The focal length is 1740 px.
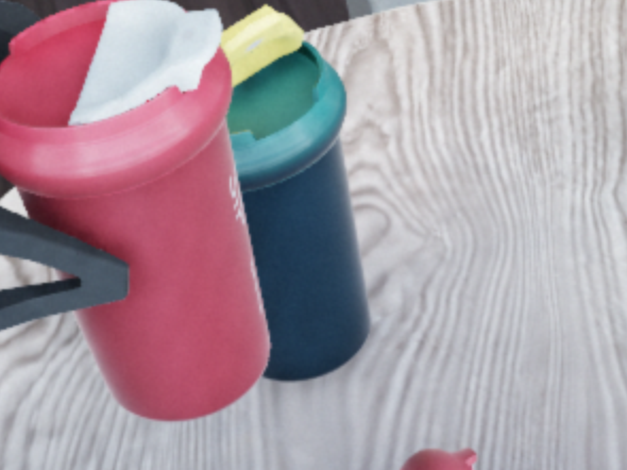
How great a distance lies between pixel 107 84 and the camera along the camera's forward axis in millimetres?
555

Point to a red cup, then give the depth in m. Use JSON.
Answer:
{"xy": [109, 115], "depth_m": 0.538}

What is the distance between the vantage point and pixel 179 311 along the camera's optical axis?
1.935 ft

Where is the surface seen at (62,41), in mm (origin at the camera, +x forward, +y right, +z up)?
(589, -86, 66)

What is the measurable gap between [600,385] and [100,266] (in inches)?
9.96

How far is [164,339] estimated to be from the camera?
0.60 meters

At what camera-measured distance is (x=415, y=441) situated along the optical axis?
719 mm

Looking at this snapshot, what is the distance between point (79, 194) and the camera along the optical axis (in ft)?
1.79

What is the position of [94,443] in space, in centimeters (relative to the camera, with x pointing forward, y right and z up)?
(75.7, -9.6, -9.1)

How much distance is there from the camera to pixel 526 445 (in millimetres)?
705

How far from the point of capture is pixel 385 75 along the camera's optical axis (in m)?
0.94

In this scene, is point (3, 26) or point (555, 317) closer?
point (3, 26)

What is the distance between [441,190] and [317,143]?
0.582ft

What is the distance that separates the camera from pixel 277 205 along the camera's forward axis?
694 mm

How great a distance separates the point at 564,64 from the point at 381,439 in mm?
274

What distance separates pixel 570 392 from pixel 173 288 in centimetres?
21.3

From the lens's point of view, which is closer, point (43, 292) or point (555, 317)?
point (43, 292)

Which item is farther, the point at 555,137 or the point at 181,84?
the point at 555,137
